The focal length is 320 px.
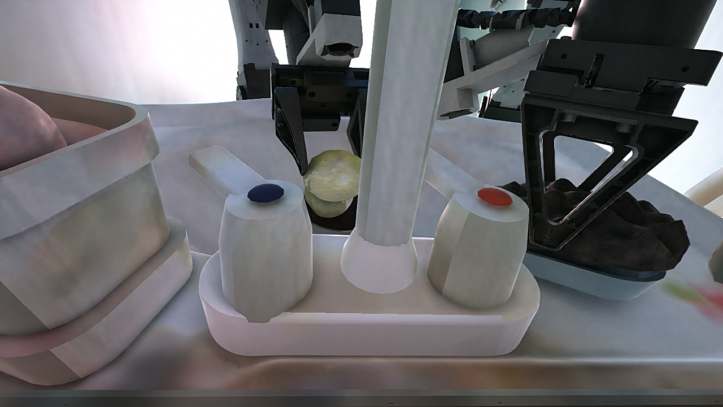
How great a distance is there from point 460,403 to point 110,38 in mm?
532

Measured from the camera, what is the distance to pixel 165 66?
53.9 centimetres

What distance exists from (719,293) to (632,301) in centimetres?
6.8

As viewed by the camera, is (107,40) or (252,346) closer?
(252,346)

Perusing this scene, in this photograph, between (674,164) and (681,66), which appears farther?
(674,164)

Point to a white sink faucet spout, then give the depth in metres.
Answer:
(409, 46), 0.102 metres

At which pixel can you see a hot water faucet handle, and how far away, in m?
(457, 262), 0.141 m

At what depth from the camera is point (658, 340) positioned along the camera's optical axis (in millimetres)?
175

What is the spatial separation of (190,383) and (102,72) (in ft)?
1.379

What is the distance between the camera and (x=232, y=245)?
0.124 m

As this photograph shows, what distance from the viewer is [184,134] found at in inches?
14.73

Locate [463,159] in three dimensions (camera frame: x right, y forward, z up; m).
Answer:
(0.137, 0.433, 0.059)

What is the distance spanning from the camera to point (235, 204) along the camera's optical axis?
128mm

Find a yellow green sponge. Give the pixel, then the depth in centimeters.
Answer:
(329, 181), 27.7 centimeters

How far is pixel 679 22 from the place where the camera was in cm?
14.9

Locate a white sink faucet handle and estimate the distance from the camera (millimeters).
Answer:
(251, 247), 123 millimeters

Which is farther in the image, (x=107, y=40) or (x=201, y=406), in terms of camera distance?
(x=107, y=40)

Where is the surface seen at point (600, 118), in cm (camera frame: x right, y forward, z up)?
(10.1, 13.5, 3.6)

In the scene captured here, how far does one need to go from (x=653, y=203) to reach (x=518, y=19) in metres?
0.227

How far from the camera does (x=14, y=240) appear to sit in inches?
3.90

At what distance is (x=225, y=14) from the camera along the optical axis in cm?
83.6
